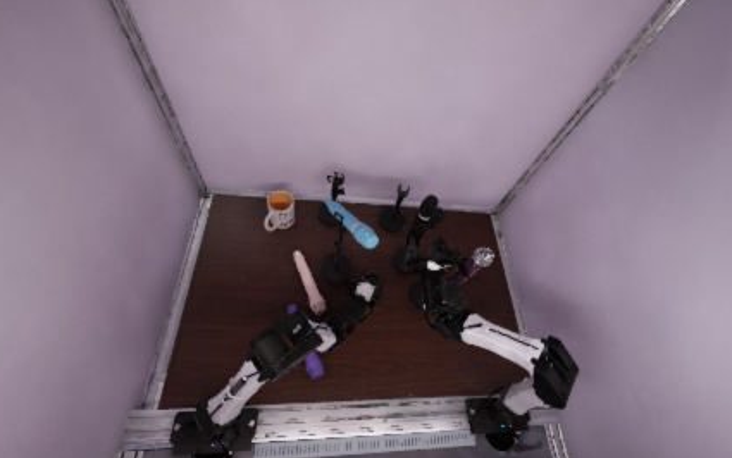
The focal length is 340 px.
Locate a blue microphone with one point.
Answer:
[359, 229]

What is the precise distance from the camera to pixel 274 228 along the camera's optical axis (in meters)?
1.227

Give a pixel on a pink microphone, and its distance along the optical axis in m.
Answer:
(305, 274), 1.127 m

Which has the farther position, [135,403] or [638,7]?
[135,403]

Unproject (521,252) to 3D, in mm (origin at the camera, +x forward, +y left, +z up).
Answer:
(1286, -618, -92)

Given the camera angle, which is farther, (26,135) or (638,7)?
(638,7)

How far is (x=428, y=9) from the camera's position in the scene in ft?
2.508

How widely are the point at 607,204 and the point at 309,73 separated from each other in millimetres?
892

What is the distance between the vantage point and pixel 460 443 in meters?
0.960

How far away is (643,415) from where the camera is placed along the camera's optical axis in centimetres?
75.2

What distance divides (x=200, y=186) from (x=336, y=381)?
0.832 meters

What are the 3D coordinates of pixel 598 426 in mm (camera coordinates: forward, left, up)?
(876, -643, -543)

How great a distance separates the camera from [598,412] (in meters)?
0.879

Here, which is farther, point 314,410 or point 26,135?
point 314,410

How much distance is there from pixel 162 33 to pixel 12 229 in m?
0.536

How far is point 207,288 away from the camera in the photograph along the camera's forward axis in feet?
3.603

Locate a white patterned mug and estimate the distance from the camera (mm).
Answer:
[286,219], 1196 mm

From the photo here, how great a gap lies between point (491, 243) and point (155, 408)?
1218 millimetres

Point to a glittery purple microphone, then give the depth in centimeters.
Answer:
[476,264], 85.6 centimeters

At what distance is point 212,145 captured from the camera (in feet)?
3.712

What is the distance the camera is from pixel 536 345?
27.09 inches
